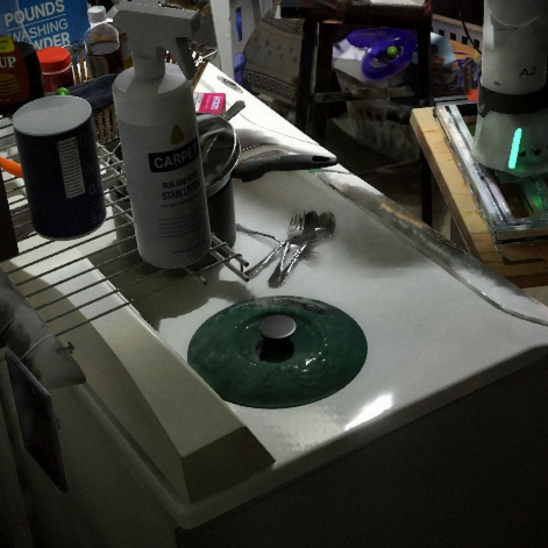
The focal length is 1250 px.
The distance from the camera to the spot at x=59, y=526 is 2.1 m.
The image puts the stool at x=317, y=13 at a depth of 3.2 m.
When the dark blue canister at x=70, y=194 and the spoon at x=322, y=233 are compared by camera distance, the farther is the spoon.
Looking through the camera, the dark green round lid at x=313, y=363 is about 1.6 m away.
